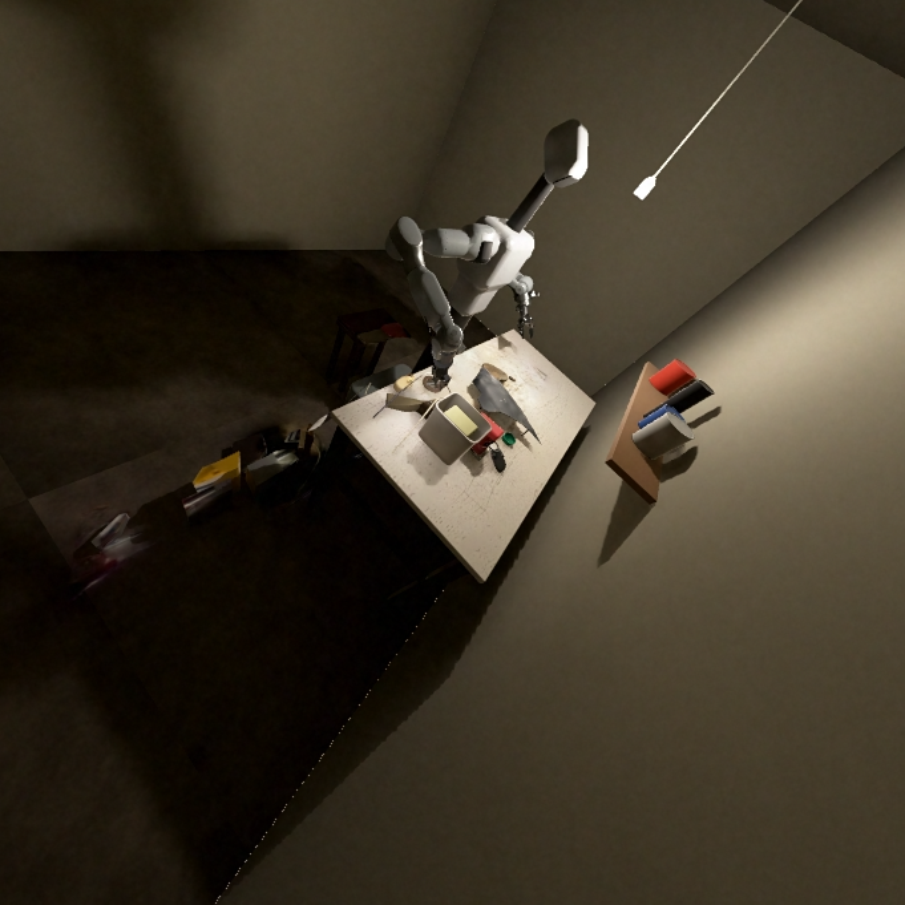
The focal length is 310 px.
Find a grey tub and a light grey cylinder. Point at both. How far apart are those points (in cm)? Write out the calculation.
Grey tub: pixel (444, 431), depth ≈ 108.9 cm
Light grey cylinder: pixel (647, 443), depth ≈ 94.0 cm
Difference across the image ≈ 61.0 cm
Depth difference = 108.9 − 94.0 = 14.9 cm
Straight-line distance = √(difference across the image² + depth difference²) = √(61.0² + 14.9²) = 62.8 cm
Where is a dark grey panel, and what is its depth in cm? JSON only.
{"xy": [489, 392], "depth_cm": 144.7}
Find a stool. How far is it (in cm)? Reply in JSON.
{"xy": [366, 326], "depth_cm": 193.0}
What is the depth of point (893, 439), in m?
0.48
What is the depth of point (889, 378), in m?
0.58
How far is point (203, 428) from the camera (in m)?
1.67
